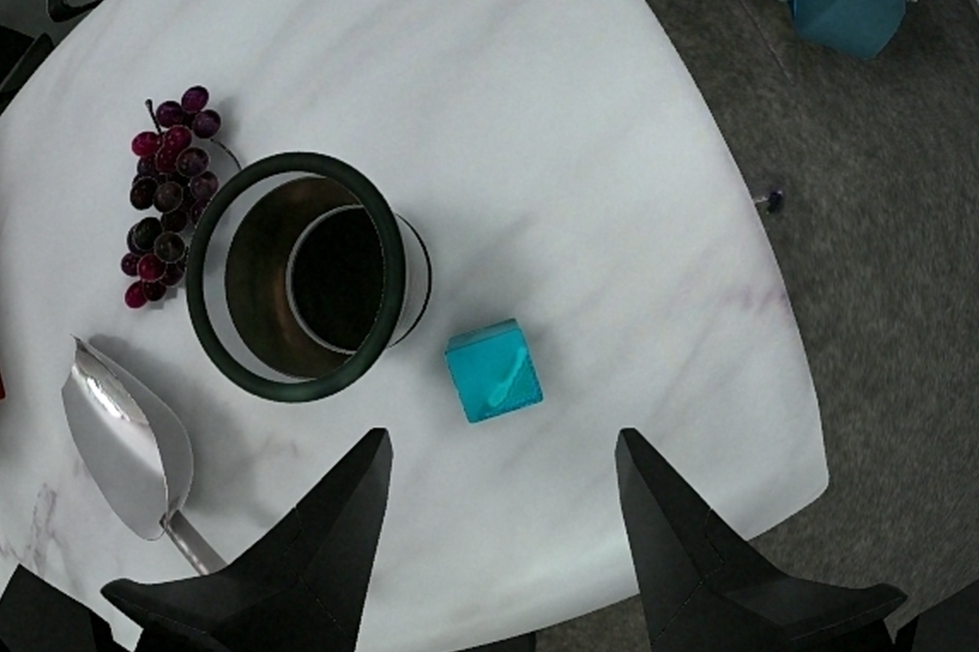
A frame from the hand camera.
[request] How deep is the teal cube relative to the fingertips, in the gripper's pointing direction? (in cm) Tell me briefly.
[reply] 8.5 centimeters.
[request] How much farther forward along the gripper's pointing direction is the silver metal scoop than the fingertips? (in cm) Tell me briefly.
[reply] Estimated 7.6 centimeters.
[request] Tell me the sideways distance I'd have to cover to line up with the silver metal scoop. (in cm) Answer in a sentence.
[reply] That's 27.5 centimeters left.
